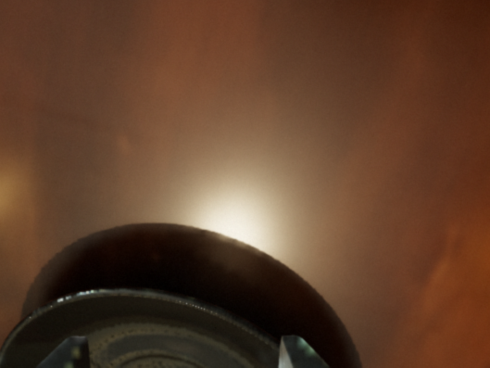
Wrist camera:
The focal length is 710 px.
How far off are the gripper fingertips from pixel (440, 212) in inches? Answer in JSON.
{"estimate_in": 6.1}
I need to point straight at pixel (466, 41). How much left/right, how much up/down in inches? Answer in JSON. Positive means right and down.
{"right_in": 3.3, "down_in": -0.7}
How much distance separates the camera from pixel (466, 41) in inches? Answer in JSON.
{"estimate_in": 8.5}
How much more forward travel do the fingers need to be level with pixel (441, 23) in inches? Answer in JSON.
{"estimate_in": 4.9}
